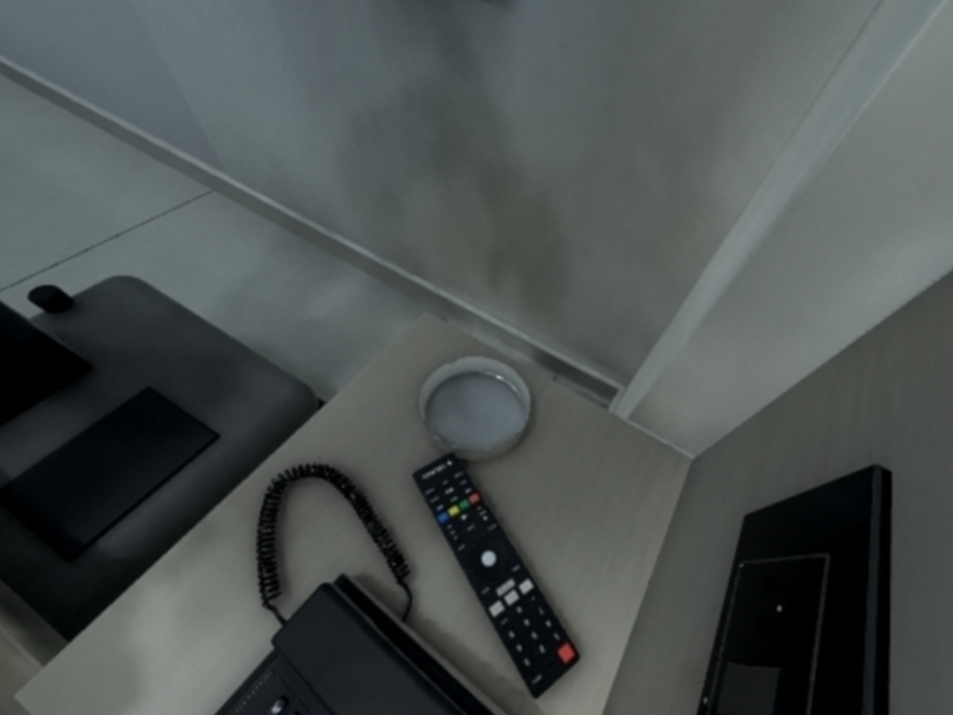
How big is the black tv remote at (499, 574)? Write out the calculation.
Physical span ≈ 20.6 cm
Edge pixels: (436, 460), (558, 680)
Span in pixels = √((558 - 436)² + (680 - 460)²) = 252 px
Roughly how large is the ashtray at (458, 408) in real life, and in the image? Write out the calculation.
Physical span ≈ 12.1 cm
Edge pixels: (419, 408), (530, 408)
Span in pixels = 530 - 419 = 111 px
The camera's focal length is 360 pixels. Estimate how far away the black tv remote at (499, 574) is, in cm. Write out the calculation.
Depth = focal length × physical span / span in pixels = 360 × 20.6 / 252 = 29.4 cm
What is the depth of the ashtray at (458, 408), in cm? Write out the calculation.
Depth = focal length × physical span / span in pixels = 360 × 12.1 / 111 = 39.2 cm
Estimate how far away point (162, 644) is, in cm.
27.4
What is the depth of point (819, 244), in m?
0.208
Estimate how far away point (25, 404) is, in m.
0.503
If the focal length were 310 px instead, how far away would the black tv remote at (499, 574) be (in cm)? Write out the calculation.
Depth = focal length × physical span / span in pixels = 310 × 20.6 / 252 = 25.3 cm
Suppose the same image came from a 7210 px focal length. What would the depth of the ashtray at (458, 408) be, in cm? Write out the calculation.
Depth = focal length × physical span / span in pixels = 7210 × 12.1 / 111 = 786.0 cm
